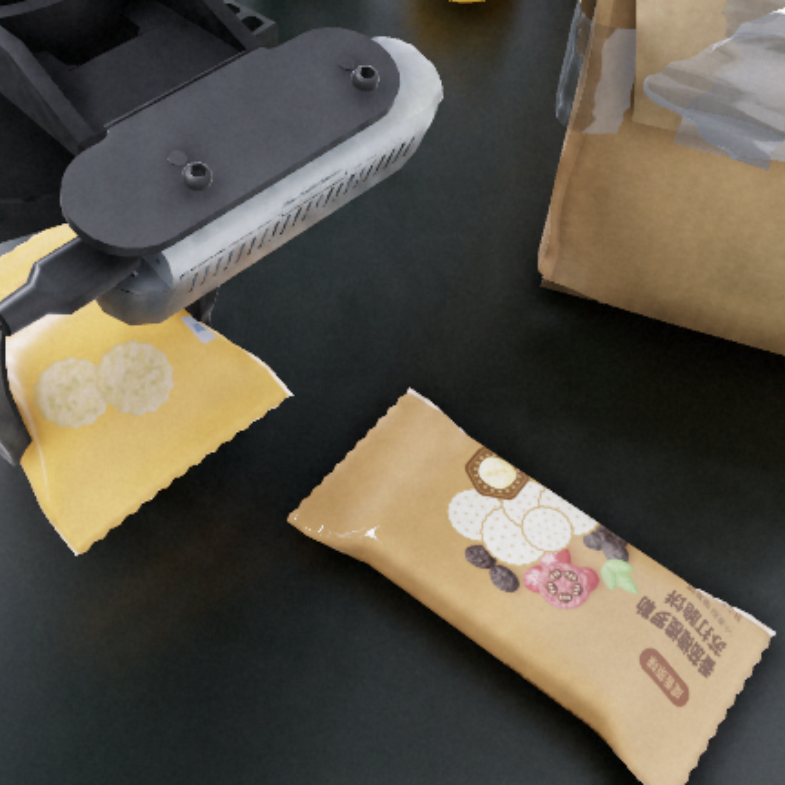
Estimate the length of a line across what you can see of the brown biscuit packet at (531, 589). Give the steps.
Physical span ≈ 13.8 cm
Opposite edges: (340, 461), (725, 718)
Span in pixels = √((725 - 340)² + (718 - 461)²) = 463 px
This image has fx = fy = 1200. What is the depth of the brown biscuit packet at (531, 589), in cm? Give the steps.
Distance = focal length × physical span / span in pixels = 1200 × 13.8 / 463 = 35.8 cm
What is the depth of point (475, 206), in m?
0.473
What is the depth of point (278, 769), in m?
0.341
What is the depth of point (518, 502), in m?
0.375
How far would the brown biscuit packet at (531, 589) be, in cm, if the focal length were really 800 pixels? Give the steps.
Distance = focal length × physical span / span in pixels = 800 × 13.8 / 463 = 23.8 cm
